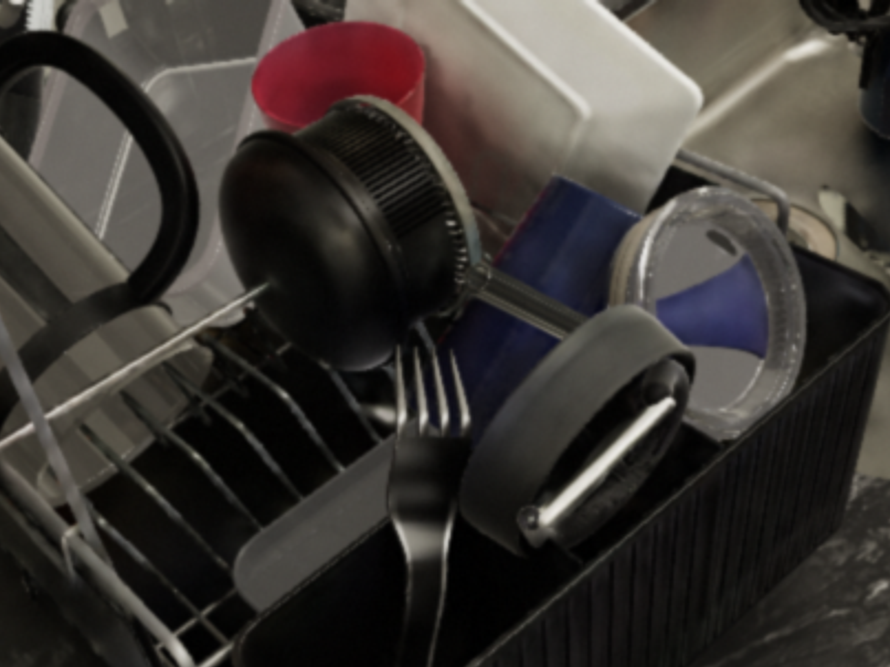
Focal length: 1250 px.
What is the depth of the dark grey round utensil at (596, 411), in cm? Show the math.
True size: about 8.1 cm
Edge pixels: (494, 540), (664, 328)
Size in the image = sqrt((664 - 494)^2 + (540 - 328)^2) = 272 px
Distance = focal length * true size / size in the image = 1250 * 8.1 / 272 = 37.2 cm
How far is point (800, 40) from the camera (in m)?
1.039
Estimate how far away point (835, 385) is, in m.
0.424
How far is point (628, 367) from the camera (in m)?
0.357
